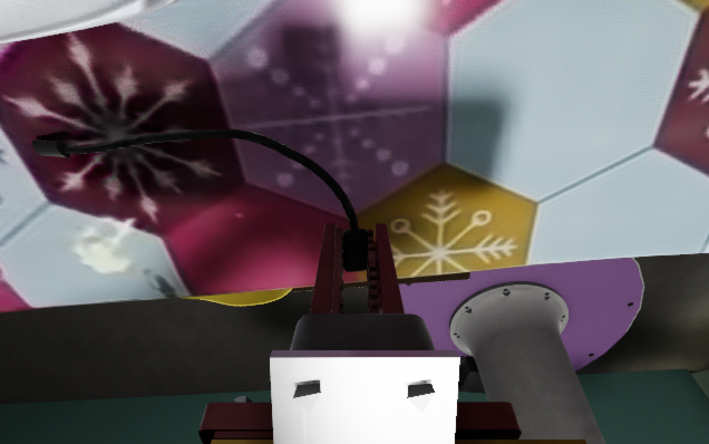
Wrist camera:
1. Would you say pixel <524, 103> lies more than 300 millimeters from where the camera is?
Nope
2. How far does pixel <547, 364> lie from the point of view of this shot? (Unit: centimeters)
76.0
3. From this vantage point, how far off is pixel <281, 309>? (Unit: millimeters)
1367
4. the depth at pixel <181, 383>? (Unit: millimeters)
1616
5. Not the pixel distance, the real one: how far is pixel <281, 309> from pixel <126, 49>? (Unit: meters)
1.258
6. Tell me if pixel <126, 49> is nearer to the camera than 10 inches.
Yep
